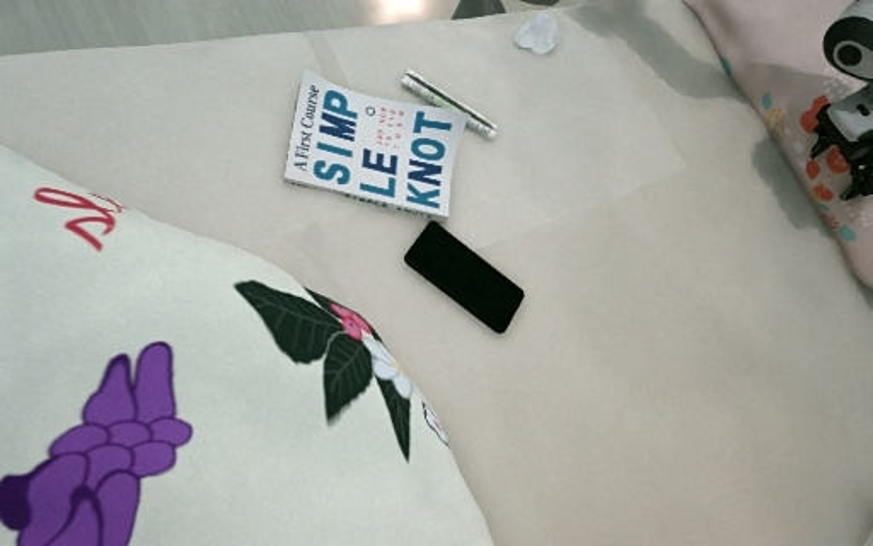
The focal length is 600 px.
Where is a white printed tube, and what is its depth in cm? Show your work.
Pixel: (437, 96)
Edge pixels: (405, 75), (496, 134)
Apparent size = sqrt((496 - 405)**2 + (134 - 75)**2) = 108 px
Real size ~ 14.7 cm
Distance from the camera = focal length * real size / apparent size = 600 * 14.7 / 108 = 81.7 cm
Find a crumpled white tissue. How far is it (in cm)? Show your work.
Pixel: (539, 38)
Edge pixels: (526, 22), (552, 47)
Apparent size = sqrt((552 - 526)**2 + (47 - 22)**2) = 36 px
Real size ~ 5.9 cm
Distance from the camera = focal length * real size / apparent size = 600 * 5.9 / 36 = 98.3 cm
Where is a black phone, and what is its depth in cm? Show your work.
Pixel: (452, 263)
Edge pixels: (416, 239), (514, 315)
Apparent size = sqrt((514 - 416)**2 + (315 - 239)**2) = 124 px
Real size ~ 15.2 cm
Distance from the camera = focal length * real size / apparent size = 600 * 15.2 / 124 = 73.5 cm
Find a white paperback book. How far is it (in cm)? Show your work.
Pixel: (389, 137)
Edge pixels: (291, 125), (453, 164)
Apparent size = sqrt((453 - 291)**2 + (164 - 125)**2) = 167 px
Real size ~ 20.4 cm
Distance from the camera = focal length * real size / apparent size = 600 * 20.4 / 167 = 73.3 cm
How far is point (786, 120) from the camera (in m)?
1.088
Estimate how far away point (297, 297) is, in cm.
52.1
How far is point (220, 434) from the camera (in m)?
0.476
